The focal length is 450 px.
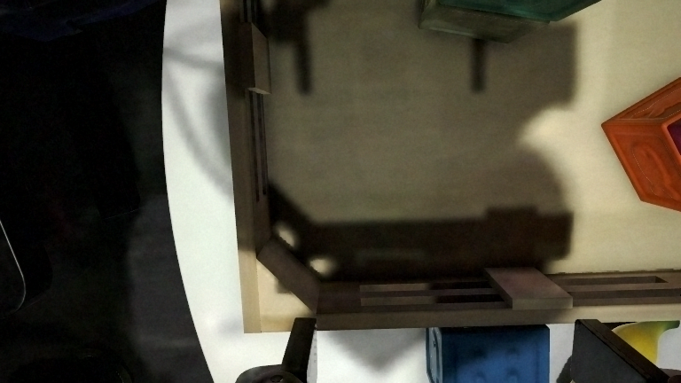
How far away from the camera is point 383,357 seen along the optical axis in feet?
0.945

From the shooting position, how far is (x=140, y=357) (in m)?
1.078

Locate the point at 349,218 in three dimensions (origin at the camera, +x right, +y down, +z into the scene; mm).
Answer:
(6, 16, 270)

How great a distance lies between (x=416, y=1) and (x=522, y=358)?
198mm

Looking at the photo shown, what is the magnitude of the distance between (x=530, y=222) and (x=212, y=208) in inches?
7.53

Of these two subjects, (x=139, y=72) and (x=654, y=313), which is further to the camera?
(x=139, y=72)

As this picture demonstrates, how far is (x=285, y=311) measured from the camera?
228mm

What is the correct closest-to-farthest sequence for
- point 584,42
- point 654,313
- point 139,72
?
point 654,313 → point 584,42 → point 139,72

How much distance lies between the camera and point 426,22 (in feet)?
0.771

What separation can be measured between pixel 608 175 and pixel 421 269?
0.122 meters

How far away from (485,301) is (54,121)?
105.2 centimetres

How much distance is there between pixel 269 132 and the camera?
0.863ft

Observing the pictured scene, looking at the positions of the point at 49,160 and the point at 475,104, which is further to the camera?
the point at 49,160

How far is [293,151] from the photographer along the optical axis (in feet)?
0.868

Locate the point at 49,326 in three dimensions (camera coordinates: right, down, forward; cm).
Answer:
(-68.7, 31.9, 106.8)

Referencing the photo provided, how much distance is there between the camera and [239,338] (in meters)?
0.287

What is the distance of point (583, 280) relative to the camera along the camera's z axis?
0.265 metres
